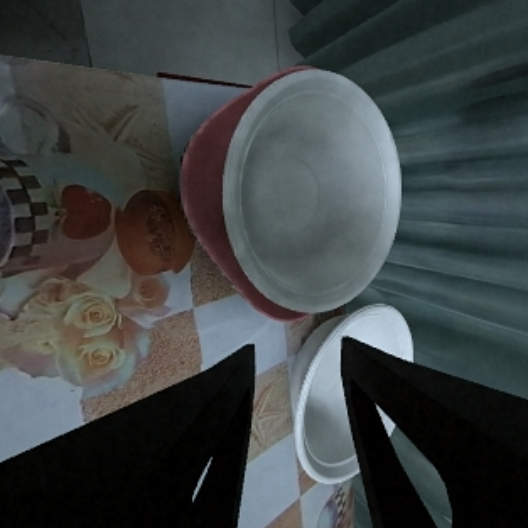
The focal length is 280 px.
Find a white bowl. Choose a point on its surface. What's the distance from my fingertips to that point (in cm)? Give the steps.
Where the fingertips would meet: at (298, 358), depth ≈ 9.9 cm
White bowl: at (282, 220), depth ≈ 19.5 cm
Forward = object depth − fingertip depth = 19.5 − 9.9 = 9.6 cm
Right of the fingertips ≈ -0.6 cm
Down from the fingertips ≈ -5.1 cm
Distance = √(forward² + right² + down²) = √(9.6² + (-0.6)² + (-5.1)²) = 10.9 cm
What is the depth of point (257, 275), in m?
0.137
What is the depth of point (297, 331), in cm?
23.5
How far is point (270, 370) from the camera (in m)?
0.222
